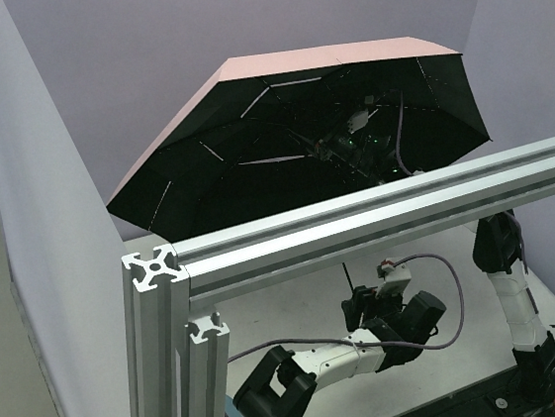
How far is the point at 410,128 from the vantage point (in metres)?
1.947

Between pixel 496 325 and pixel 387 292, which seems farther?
pixel 496 325

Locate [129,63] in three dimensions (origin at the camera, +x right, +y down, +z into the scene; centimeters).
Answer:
(-30.8, -30.0, 175.4)

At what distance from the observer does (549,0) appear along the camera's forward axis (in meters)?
1.882

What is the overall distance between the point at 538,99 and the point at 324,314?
727 mm

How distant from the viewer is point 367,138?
5.551 ft

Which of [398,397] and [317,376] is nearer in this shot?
[317,376]

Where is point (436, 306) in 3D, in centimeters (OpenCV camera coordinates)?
(27.5, 16.9, 143.4)

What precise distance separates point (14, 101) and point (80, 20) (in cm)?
48.8

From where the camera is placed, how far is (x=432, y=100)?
73.12 inches

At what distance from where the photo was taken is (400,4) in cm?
199.3

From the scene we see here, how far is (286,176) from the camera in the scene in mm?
2040

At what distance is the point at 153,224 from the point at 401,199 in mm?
1199

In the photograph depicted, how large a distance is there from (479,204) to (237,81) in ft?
3.088

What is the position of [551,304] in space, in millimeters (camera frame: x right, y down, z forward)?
(669, 234, 2015)

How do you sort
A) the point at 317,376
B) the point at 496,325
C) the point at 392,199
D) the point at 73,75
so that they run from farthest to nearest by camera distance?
the point at 496,325 > the point at 73,75 > the point at 317,376 > the point at 392,199

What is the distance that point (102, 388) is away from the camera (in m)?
1.133

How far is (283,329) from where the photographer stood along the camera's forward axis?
1895 mm

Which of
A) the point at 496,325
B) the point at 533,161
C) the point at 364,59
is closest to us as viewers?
the point at 533,161

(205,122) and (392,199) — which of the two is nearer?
(392,199)

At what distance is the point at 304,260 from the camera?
2.270 feet

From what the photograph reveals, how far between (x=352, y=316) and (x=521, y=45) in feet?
2.854

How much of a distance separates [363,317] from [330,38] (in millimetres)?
735
